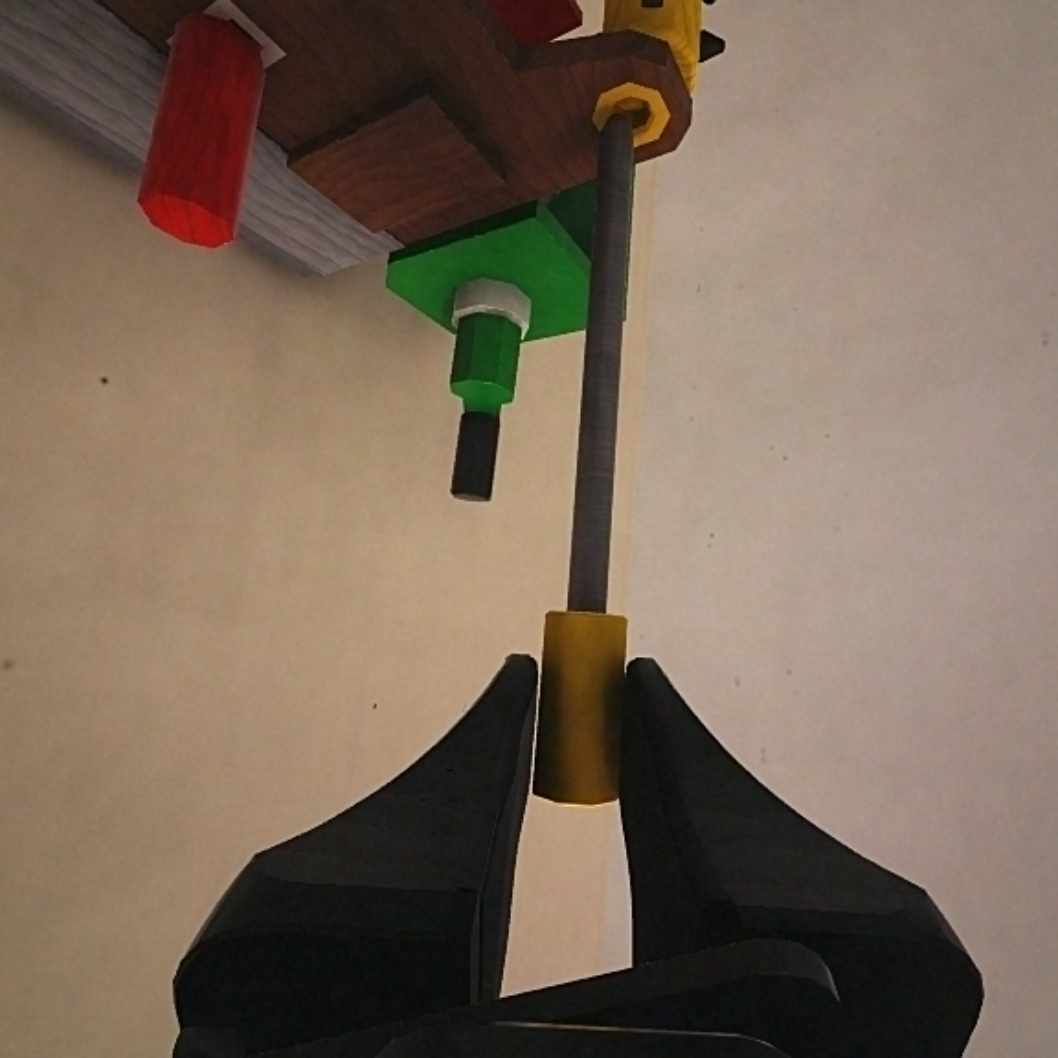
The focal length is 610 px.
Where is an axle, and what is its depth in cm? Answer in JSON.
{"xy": [568, 700], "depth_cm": 11.1}
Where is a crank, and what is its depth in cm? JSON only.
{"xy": [480, 337], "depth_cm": 20.3}
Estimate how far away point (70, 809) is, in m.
0.158
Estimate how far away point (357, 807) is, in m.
0.068
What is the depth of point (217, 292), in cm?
19.4
